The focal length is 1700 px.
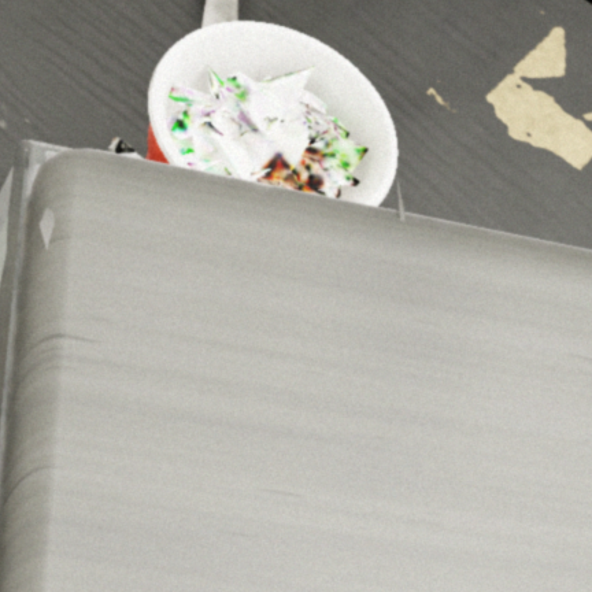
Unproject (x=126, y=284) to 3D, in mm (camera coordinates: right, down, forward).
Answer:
(-32, -2, 325)

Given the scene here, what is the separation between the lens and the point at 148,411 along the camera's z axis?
1.023 feet

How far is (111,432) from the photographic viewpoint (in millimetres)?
307

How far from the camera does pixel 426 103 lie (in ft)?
2.225

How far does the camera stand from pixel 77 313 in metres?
0.318

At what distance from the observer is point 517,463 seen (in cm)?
33.4

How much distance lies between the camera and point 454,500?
1.064 ft

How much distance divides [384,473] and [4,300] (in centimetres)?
8.2

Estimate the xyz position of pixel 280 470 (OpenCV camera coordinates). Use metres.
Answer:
(-0.003, 0.032, 0.315)

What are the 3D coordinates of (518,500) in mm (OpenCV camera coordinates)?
(43, 39, 329)

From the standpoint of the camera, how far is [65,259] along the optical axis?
1.062ft

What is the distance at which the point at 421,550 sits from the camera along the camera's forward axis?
31.6 centimetres

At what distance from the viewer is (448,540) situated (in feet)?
1.046
